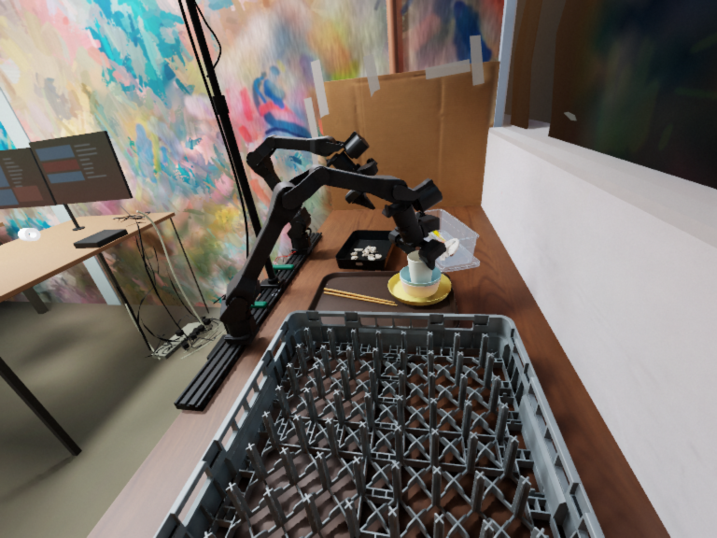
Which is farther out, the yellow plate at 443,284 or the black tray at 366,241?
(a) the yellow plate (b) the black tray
(b)
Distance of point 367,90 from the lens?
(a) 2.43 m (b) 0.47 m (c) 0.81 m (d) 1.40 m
(d)
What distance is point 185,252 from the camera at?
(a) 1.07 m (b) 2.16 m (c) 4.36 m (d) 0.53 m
(b)
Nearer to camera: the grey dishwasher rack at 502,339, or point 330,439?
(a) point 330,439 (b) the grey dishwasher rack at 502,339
(a)
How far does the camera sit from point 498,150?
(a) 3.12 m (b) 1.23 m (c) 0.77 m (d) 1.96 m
(b)
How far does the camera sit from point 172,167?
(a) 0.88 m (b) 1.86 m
(b)
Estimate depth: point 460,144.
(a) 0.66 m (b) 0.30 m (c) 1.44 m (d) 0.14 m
(c)
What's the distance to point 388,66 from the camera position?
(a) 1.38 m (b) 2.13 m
(a)
